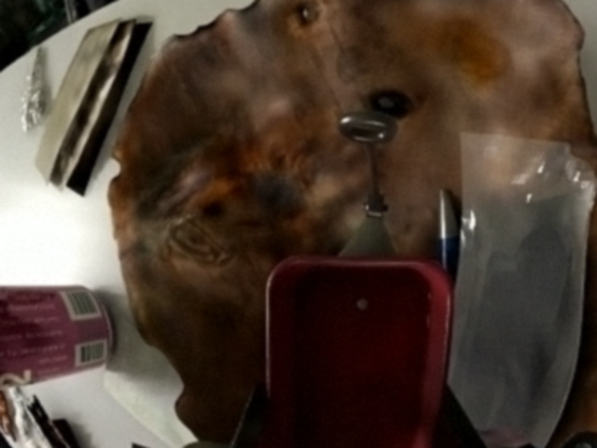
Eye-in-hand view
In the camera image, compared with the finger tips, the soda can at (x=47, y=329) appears higher.
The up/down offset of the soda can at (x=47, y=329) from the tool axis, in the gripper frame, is 1.4 cm down.
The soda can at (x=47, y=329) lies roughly 17.7 cm from the fingertips.
